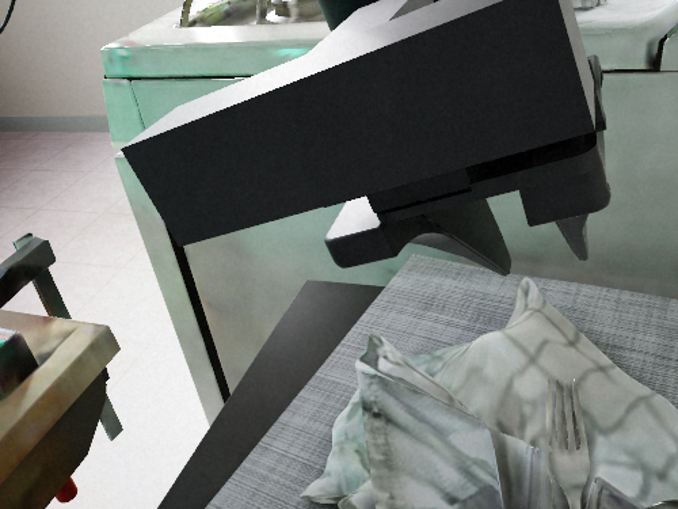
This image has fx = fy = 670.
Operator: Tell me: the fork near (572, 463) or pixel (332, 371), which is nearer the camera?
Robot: the fork near (572, 463)
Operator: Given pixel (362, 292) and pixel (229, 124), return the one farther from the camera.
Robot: pixel (362, 292)
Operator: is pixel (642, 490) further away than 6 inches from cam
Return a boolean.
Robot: true
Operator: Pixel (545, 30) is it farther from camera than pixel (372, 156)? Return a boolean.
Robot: false
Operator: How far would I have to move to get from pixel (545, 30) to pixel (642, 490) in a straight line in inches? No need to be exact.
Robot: approximately 13 inches
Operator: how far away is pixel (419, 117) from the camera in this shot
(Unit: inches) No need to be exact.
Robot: approximately 5 inches
